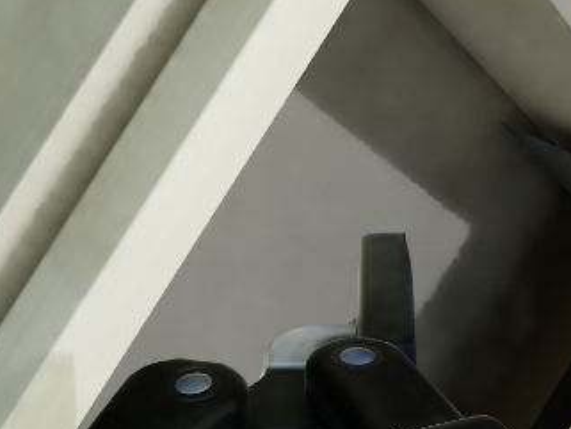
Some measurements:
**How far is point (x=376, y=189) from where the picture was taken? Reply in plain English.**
Relative to the camera, point (x=376, y=189) sits at a depth of 456 millimeters.

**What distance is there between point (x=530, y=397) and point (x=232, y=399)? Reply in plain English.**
The estimated distance from point (x=232, y=399) to point (x=530, y=397) is 543 millimeters.

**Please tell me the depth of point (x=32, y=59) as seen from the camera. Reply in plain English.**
The range from the camera to point (x=32, y=59) is 277 millimeters.

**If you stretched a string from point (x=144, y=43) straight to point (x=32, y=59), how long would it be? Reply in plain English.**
Taking depth into account, point (x=144, y=43) and point (x=32, y=59) are 33 millimeters apart.

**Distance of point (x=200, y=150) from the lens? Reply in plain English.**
The estimated depth of point (x=200, y=150) from the camera is 234 millimeters.

